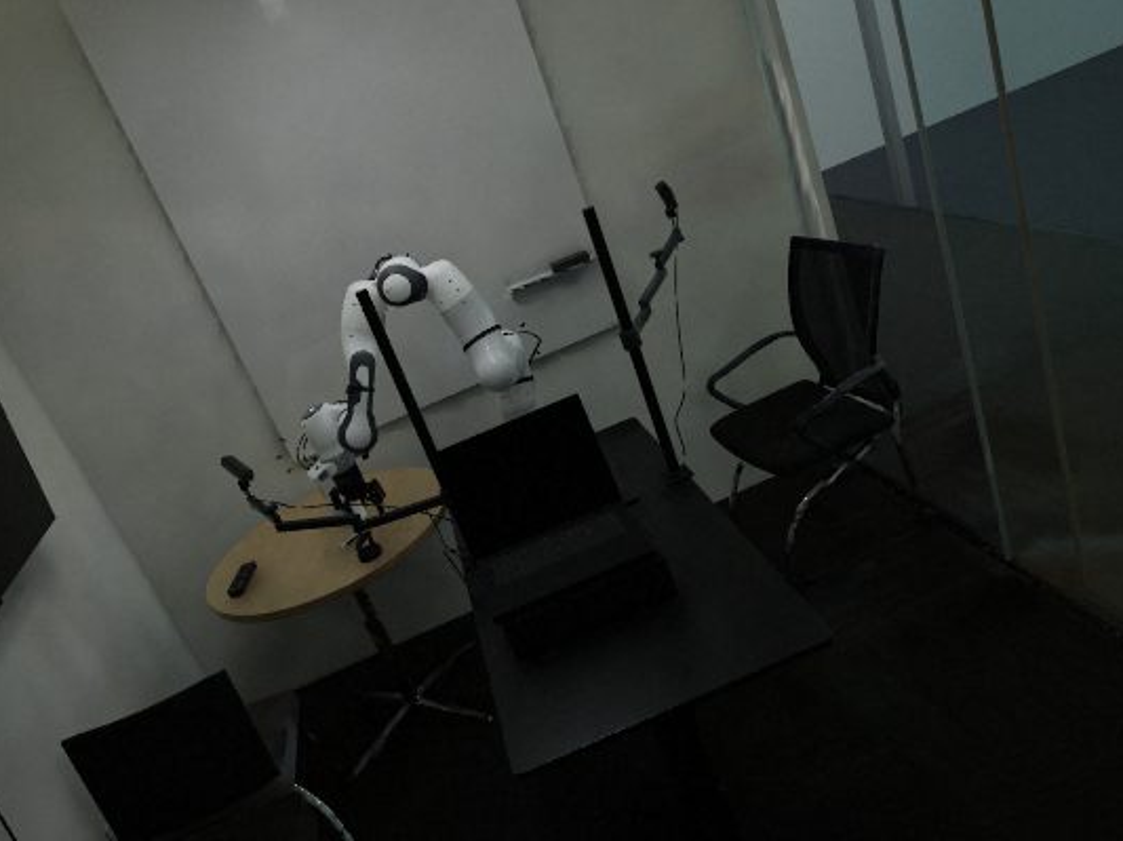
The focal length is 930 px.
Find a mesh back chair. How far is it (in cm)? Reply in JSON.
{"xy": [826, 310], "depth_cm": 296.3}
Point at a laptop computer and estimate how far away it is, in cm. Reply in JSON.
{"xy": [572, 532], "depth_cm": 201.0}
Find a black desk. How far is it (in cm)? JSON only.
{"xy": [647, 624], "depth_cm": 181.6}
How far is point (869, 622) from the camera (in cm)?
263.5
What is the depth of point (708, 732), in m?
2.477
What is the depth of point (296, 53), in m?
2.739
